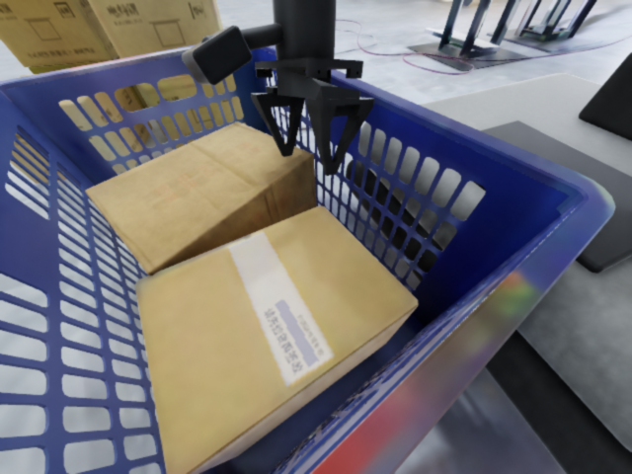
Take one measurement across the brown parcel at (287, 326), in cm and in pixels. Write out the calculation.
Physical span ~ 22.6 cm
Opposite edges: (151, 383), (399, 281)
Apparent span = sqrt((399 - 151)**2 + (383 - 281)**2) = 268 px
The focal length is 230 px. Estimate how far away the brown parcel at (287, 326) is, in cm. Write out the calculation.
Depth = focal length * physical span / apparent span = 230 * 22.6 / 268 = 19.4 cm
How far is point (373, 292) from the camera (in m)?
0.22
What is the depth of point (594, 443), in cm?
18.9
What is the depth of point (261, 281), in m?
0.23
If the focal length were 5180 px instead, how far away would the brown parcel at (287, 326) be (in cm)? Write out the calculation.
Depth = focal length * physical span / apparent span = 5180 * 22.6 / 268 = 436.8 cm
